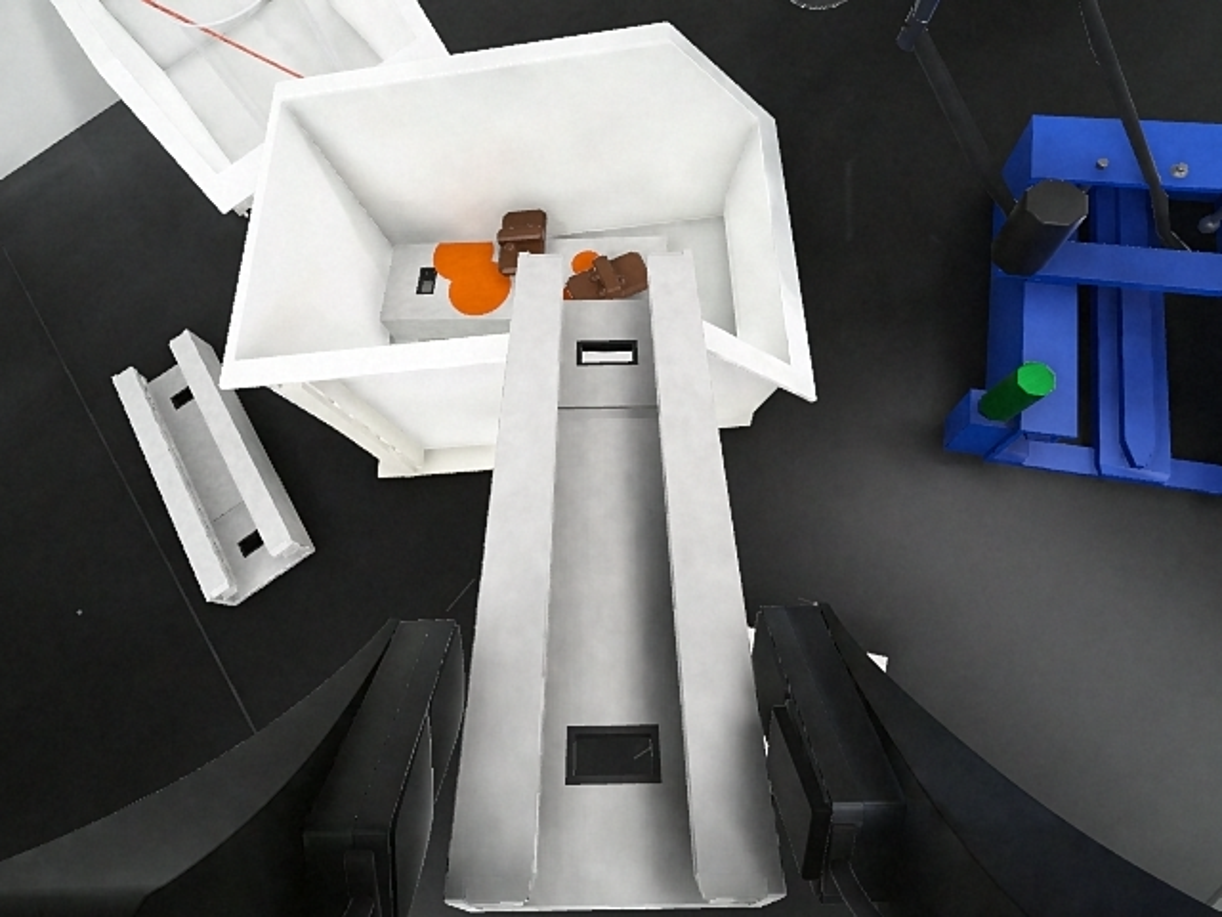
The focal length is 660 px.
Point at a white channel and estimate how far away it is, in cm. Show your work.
Pixel: (594, 463)
Edge pixels: (607, 300), (614, 909)
Span in the image = √((614 − 607)² + (909 − 300)²) = 609 px
True span ≈ 14.6 cm
Distance = focal length × true span ÷ span in the image = 660 × 14.6 ÷ 609 = 15.8 cm
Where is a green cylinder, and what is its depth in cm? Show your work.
Pixel: (1028, 390)
Edge pixels: (987, 416), (1048, 368)
Span in the image = √((1048 − 987)² + (416 − 368)²) = 78 px
True span ≈ 3.0 cm
Distance = focal length × true span ÷ span in the image = 660 × 3.0 ÷ 78 = 25.4 cm
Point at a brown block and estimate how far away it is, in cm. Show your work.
Pixel: (512, 234)
Edge pixels: (498, 244), (545, 241)
Span in the image = √((545 − 498)² + (244 − 241)²) = 47 px
True span ≈ 2.5 cm
Distance = focal length × true span ÷ span in the image = 660 × 2.5 ÷ 47 = 35.1 cm
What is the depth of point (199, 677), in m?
0.32
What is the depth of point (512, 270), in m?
0.34
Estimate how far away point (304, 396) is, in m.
0.25
